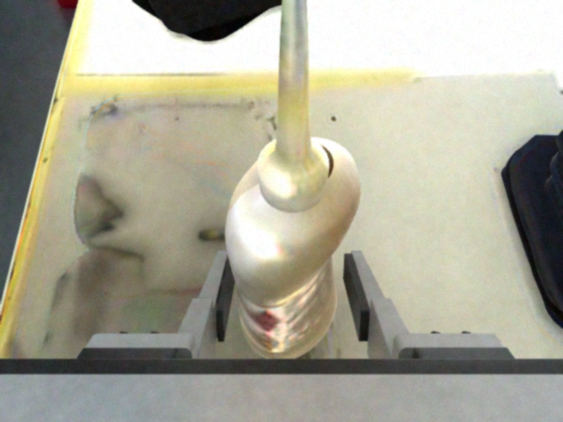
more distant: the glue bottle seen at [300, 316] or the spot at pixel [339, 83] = The spot at pixel [339, 83].
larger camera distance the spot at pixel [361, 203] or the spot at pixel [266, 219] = The spot at pixel [361, 203].
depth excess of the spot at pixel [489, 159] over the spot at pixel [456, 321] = 0.053 meters.
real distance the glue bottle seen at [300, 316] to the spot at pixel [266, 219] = 0.060 meters.
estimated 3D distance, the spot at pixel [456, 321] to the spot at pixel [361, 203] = 0.085 meters.
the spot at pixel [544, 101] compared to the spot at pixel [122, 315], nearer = The spot at pixel [122, 315].
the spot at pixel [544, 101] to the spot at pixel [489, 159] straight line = 0.069 meters.
